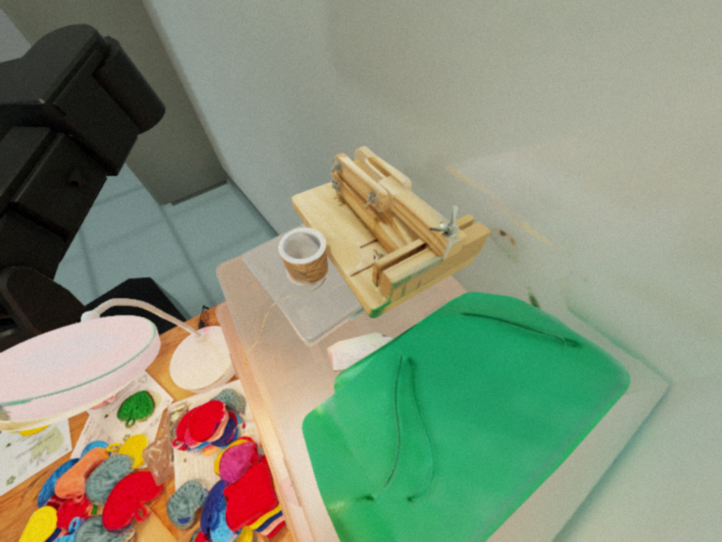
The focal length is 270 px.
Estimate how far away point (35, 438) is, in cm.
36.3
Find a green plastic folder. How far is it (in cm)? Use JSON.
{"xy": [384, 438], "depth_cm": 20.9}
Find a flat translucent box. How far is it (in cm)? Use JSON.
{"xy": [306, 312], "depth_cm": 28.2}
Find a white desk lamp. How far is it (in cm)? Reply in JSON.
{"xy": [121, 349], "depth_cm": 17.2}
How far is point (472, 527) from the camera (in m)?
0.191
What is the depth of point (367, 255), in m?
0.306
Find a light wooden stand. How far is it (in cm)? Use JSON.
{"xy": [384, 269], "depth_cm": 24.2}
